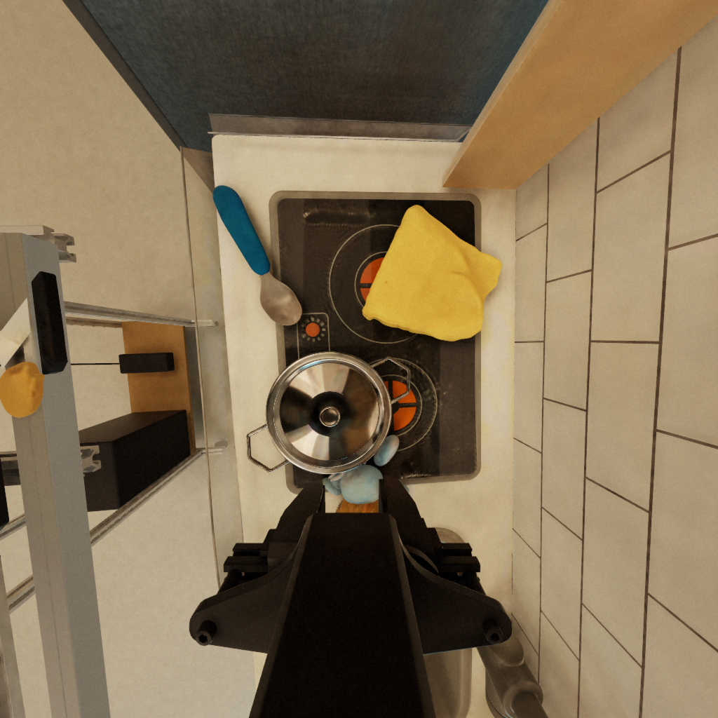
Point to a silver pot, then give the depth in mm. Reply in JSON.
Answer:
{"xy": [274, 393], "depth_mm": 190}

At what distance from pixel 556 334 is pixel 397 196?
0.180m

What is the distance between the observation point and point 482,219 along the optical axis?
229mm

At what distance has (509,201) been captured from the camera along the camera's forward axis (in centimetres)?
23.0

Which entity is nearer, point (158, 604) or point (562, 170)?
point (562, 170)

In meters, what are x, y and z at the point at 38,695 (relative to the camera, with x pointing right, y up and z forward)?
(-1.219, -1.280, 0.908)

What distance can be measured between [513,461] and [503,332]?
13.5 centimetres

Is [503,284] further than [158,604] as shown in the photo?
No

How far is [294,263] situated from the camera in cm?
21.5

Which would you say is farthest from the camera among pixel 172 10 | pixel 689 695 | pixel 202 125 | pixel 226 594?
pixel 202 125

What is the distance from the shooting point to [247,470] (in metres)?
0.229

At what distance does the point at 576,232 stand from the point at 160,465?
37.48 inches

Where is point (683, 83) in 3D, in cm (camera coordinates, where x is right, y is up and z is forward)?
(16.1, 13.6, 11.8)

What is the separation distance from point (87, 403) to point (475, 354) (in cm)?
125.3

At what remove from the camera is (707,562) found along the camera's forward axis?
11.7 cm

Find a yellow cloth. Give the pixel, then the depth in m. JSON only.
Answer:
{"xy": [427, 291], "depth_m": 0.209}

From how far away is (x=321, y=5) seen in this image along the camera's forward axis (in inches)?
9.27

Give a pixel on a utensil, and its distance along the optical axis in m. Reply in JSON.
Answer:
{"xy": [272, 295], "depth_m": 0.211}

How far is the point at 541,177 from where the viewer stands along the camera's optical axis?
20.1 centimetres

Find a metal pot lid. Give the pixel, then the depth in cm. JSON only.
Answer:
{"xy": [338, 400], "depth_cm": 19.5}

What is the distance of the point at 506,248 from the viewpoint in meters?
0.233
